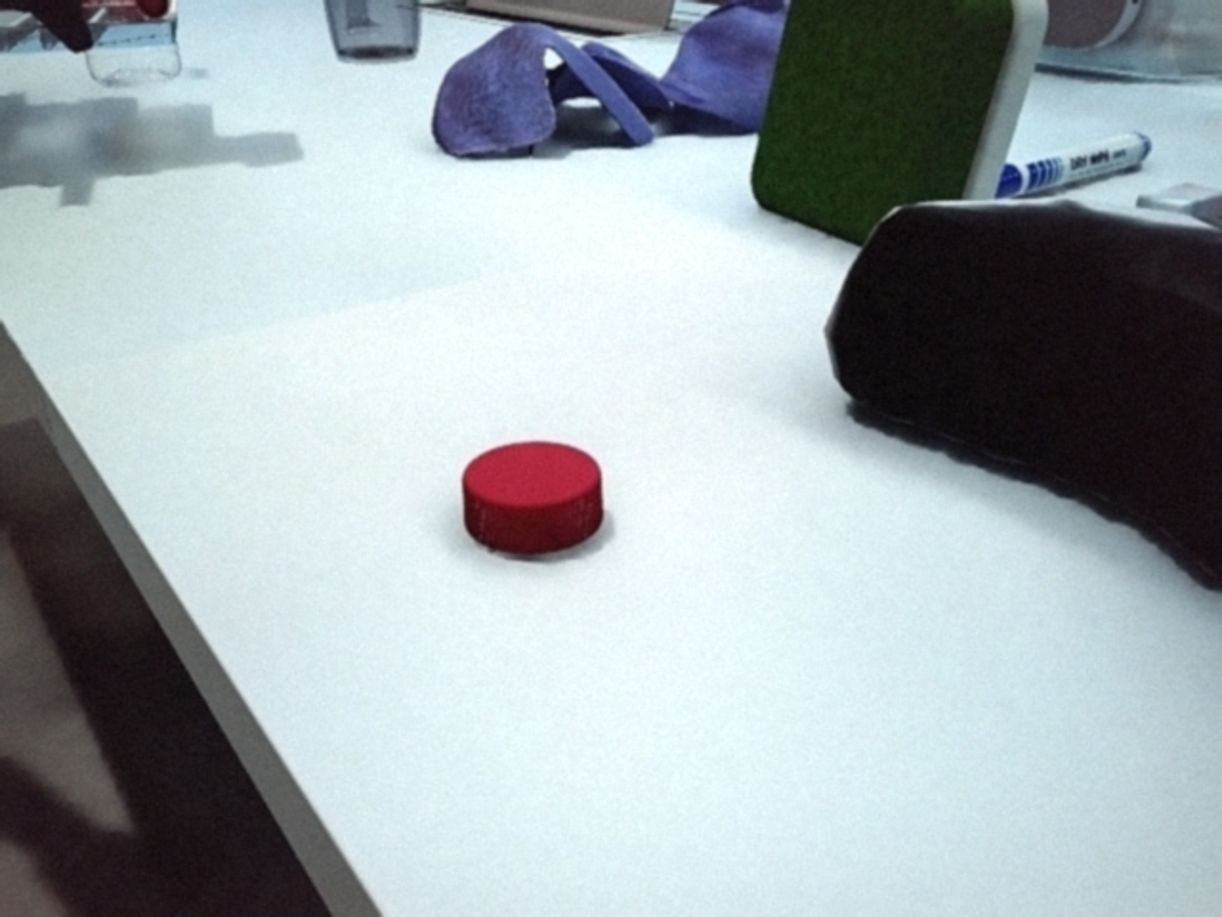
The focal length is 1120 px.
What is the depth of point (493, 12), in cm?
130.0
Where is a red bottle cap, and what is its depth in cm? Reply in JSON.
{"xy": [527, 501], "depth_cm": 23.6}
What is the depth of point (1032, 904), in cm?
15.9
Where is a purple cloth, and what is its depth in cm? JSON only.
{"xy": [747, 41], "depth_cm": 61.5}
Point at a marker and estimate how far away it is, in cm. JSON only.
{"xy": [1135, 146], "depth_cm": 53.7}
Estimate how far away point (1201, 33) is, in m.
0.748
